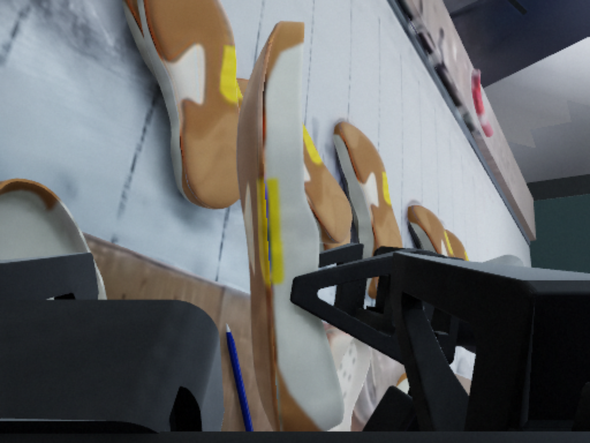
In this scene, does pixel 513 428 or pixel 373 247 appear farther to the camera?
pixel 373 247

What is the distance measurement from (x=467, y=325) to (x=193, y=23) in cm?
38.5

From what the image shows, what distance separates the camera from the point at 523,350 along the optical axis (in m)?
0.069

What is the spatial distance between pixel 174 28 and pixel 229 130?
112mm

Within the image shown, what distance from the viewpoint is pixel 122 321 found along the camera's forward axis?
60 millimetres

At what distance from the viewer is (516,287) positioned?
0.230 feet

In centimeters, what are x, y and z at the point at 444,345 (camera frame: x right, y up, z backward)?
(8.8, -7.3, -29.3)

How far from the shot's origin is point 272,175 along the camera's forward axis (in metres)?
0.272

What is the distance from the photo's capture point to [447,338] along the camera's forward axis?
0.964 feet

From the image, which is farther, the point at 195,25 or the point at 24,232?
the point at 195,25

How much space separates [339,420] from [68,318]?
0.274 m

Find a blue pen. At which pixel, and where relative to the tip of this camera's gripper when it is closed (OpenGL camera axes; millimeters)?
(244,404), offset (-35, -168, -350)

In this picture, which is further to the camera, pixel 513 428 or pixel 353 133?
pixel 353 133

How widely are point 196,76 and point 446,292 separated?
451mm

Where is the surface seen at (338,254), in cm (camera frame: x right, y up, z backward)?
(3.2, -2.4, -36.6)

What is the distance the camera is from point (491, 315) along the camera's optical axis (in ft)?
0.258

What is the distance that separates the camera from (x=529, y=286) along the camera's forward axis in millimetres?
68

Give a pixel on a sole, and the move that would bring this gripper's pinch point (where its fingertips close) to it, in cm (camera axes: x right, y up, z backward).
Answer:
[355, 147], offset (11.7, 14.1, -68.9)

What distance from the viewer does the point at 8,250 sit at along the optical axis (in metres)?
0.308
